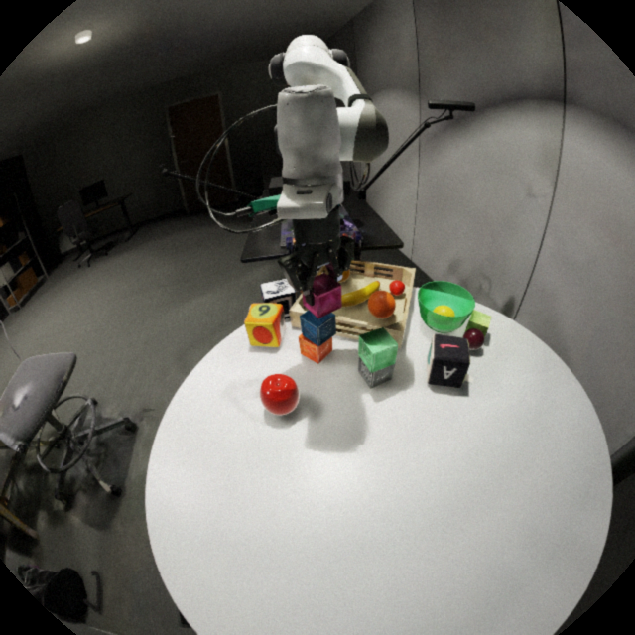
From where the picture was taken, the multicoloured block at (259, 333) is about 0.622 m away.
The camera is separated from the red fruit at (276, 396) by 0.460 m.
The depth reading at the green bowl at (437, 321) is 0.595 m.
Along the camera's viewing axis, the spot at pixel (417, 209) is 2.095 m out.
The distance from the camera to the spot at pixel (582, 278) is 0.823 m.
